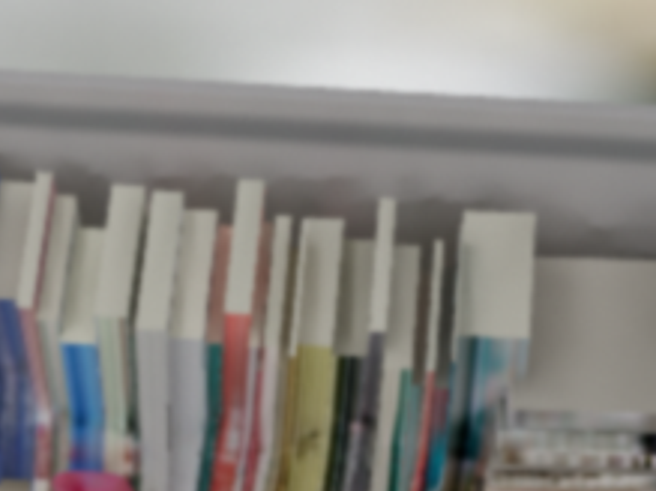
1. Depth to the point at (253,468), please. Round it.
15ft.
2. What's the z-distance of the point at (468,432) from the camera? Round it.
15ft.
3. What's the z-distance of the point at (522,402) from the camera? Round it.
15ft.
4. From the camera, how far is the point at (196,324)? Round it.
15ft.
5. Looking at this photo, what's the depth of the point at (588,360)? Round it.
15ft.
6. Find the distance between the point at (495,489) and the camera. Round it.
15ft.
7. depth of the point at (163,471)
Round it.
15ft.
